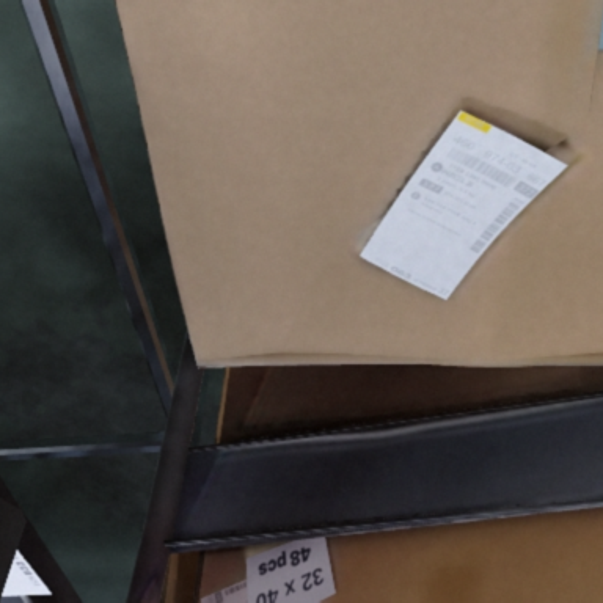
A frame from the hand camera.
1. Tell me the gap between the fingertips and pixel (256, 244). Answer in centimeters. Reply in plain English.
Around 41.5 centimetres to pixel (256, 244).
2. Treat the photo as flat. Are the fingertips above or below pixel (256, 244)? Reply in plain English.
The fingertips appear below pixel (256, 244) in the photo.
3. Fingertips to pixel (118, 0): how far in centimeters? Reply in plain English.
35.5 centimetres.
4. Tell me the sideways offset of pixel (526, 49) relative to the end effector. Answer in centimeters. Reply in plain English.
Just about 12.2 centimetres to the right.
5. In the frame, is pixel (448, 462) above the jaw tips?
No.
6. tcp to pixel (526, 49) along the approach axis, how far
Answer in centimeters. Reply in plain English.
Around 34.1 centimetres forward.
